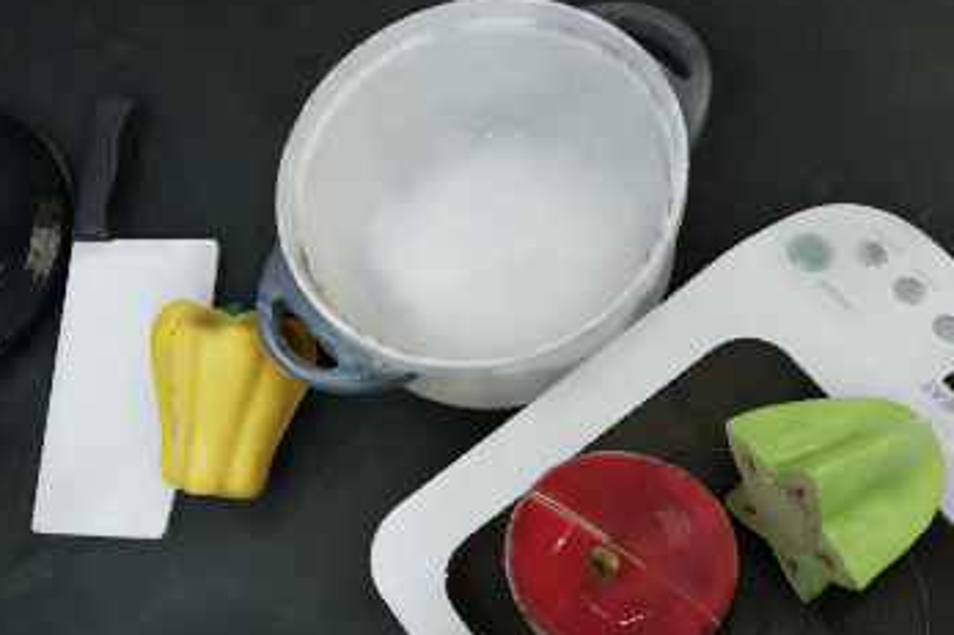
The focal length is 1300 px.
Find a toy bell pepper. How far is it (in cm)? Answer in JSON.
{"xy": [229, 347], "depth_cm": 38.0}
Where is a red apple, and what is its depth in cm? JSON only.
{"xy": [603, 487], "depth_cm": 29.9}
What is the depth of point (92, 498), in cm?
42.7
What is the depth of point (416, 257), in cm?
42.2
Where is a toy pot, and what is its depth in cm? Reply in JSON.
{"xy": [408, 174], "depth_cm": 43.1}
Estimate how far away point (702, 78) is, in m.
0.365
